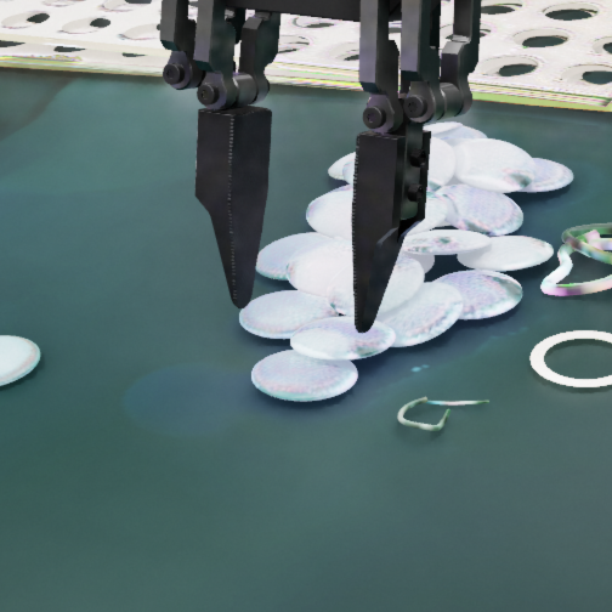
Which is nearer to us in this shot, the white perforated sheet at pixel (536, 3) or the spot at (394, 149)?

spot at (394, 149)

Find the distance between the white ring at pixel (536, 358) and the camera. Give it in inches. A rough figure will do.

21

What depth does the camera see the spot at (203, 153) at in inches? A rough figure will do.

21

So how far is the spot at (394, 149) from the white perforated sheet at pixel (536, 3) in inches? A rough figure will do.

13

